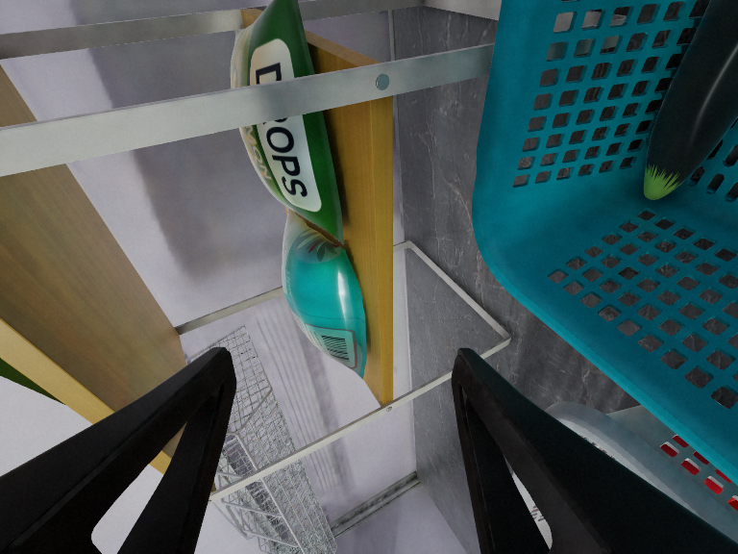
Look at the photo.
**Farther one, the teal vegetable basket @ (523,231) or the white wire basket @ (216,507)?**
the white wire basket

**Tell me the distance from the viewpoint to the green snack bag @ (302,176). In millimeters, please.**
226mm

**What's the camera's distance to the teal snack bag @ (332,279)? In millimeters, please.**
274mm

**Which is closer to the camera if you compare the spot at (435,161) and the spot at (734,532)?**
the spot at (734,532)

